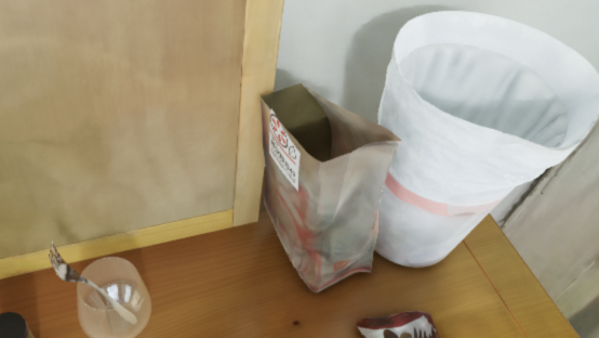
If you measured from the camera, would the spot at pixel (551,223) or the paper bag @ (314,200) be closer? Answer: paper bag @ (314,200)
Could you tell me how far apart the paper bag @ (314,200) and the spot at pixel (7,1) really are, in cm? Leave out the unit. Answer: 36.7
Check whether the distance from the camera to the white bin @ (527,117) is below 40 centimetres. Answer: no
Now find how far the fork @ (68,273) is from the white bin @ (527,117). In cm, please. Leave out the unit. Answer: 60.9
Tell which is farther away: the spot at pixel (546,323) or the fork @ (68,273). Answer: spot at pixel (546,323)
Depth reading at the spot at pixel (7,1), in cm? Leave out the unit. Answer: 44.4
